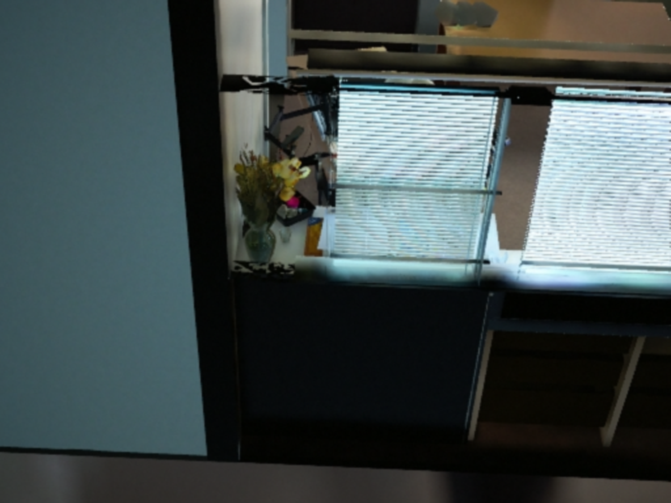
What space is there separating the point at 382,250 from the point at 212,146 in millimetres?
914

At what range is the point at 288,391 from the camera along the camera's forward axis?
4.681m

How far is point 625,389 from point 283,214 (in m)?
1.766

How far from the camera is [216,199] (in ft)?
12.432

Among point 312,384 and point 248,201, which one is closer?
point 248,201

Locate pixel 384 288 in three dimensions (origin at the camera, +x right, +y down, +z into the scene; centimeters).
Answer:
(20.6, 15.6, 423.0)

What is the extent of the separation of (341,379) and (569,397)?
42.33 inches

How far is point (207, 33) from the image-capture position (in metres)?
3.336

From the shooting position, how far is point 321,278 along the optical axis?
409.1 cm

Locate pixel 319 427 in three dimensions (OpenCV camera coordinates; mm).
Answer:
(-79, 845, 4850)

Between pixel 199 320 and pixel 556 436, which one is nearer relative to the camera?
pixel 199 320

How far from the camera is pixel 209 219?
3.852 m

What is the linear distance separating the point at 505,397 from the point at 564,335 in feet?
1.546

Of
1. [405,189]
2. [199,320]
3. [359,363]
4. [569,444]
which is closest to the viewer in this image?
[405,189]

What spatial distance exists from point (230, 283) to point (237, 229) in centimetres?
31.3

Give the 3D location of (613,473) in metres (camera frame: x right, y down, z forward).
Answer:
(1.327, 1.058, 4.817)

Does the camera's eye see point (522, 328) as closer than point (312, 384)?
Yes

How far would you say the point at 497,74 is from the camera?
11.245 ft

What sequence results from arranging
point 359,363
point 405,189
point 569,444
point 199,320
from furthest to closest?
point 569,444
point 359,363
point 199,320
point 405,189

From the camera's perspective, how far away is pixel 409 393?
4.665 m

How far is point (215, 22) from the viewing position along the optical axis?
3327mm

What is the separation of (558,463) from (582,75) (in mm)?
2144

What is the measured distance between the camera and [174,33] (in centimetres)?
334.0
